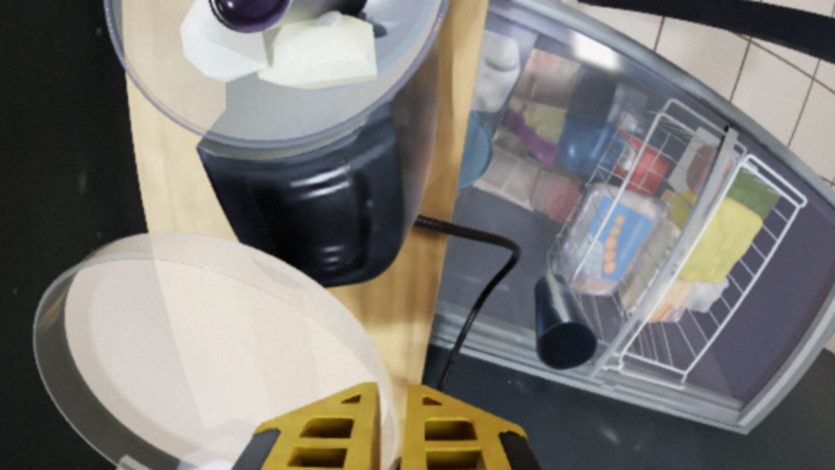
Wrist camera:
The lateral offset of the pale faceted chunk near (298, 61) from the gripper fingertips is 0.031 m to the left.
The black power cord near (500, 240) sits 0.162 m from the gripper's fingertips.
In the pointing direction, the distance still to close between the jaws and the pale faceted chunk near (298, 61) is 0.063 m.
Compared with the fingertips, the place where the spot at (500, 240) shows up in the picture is higher.
